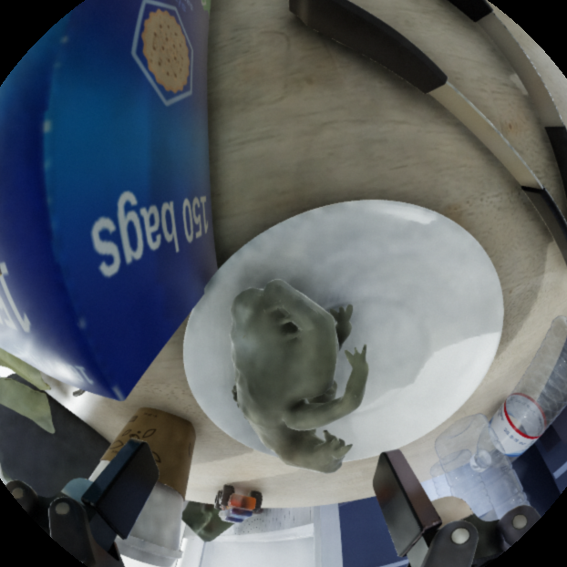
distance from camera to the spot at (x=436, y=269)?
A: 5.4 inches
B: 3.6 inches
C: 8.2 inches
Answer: B
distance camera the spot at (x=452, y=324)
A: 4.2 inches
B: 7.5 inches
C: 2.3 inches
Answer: A
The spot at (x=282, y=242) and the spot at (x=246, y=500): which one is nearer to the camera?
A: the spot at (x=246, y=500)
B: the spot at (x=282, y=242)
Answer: B
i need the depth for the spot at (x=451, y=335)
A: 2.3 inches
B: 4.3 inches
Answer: B
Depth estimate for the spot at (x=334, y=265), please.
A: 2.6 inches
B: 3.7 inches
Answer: B
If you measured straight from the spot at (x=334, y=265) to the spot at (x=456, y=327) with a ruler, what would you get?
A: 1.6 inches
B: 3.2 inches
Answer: B
